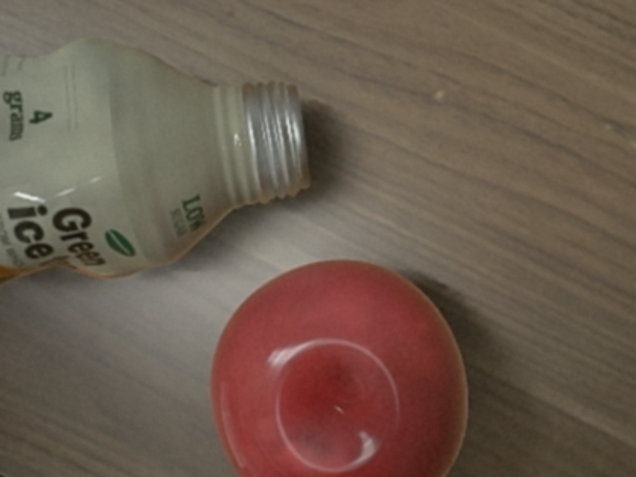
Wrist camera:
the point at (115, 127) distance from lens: 211 millimeters
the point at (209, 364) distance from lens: 267 millimeters
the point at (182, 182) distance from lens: 218 millimeters
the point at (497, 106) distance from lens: 261 millimeters
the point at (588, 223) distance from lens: 256 millimeters
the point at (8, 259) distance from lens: 215 millimeters
